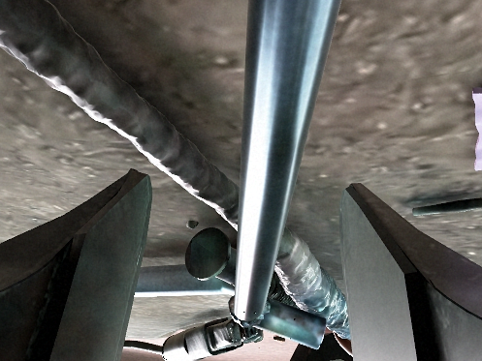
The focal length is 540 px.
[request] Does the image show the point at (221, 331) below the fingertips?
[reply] yes
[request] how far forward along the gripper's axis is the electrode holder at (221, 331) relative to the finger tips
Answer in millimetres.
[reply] 89 mm
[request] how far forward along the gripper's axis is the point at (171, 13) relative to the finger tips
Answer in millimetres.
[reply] 37 mm
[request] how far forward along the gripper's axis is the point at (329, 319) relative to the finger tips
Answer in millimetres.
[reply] 48 mm
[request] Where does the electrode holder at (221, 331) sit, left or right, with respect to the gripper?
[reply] left
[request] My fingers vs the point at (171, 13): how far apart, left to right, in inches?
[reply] 0.8 in left
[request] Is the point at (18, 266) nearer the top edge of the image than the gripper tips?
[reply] no
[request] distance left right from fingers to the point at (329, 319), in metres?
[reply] 0.052 m right
